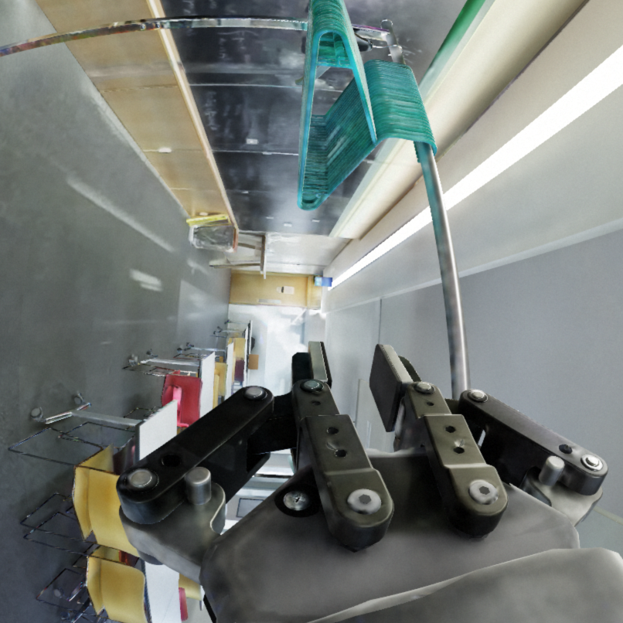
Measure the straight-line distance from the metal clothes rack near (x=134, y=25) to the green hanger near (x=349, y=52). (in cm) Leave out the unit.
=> 64
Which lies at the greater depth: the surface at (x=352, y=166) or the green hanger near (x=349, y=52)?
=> surface at (x=352, y=166)
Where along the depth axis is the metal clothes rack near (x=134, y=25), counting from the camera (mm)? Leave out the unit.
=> 650
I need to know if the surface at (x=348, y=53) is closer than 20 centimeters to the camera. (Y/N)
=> N
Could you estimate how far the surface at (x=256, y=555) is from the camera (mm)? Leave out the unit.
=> 59
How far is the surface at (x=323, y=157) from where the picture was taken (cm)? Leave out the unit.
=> 74
